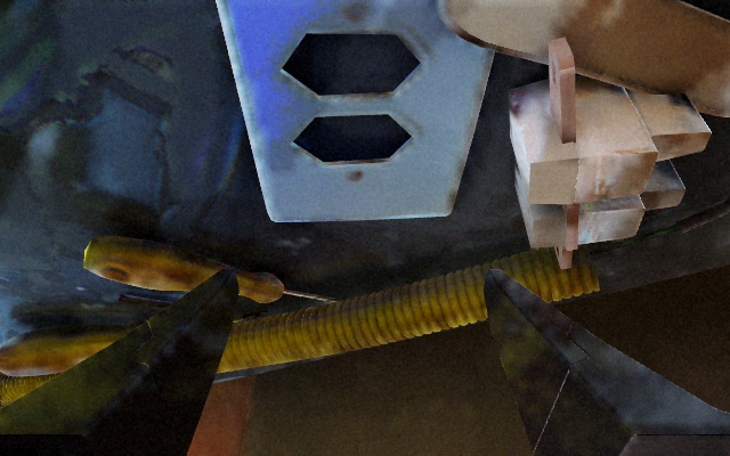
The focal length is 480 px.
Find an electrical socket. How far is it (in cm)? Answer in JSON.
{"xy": [573, 189], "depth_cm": 13.7}
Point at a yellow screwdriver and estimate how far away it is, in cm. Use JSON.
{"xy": [131, 255], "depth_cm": 19.9}
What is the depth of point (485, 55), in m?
0.132
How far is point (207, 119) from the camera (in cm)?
16.0
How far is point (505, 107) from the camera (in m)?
0.157
